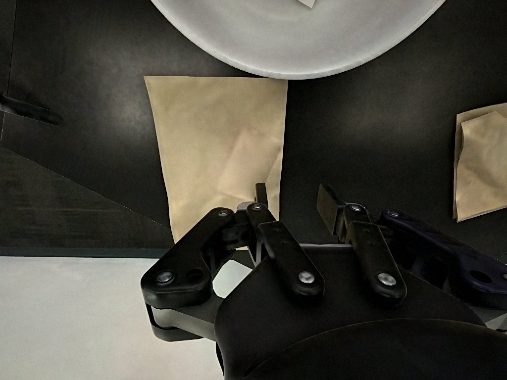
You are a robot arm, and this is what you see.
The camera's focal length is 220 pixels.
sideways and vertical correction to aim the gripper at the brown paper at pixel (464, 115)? Shift it 14.6 cm right and 5.5 cm up.
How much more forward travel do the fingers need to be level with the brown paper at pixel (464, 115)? 3.8 cm forward.
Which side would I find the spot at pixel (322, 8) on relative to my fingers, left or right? Easy: right.
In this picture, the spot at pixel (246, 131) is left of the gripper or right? Left.
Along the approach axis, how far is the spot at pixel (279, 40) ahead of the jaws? 2.1 cm along the approach axis.
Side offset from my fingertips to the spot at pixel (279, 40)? Maybe 1.2 cm left.
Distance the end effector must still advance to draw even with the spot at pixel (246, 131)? 3.2 cm.
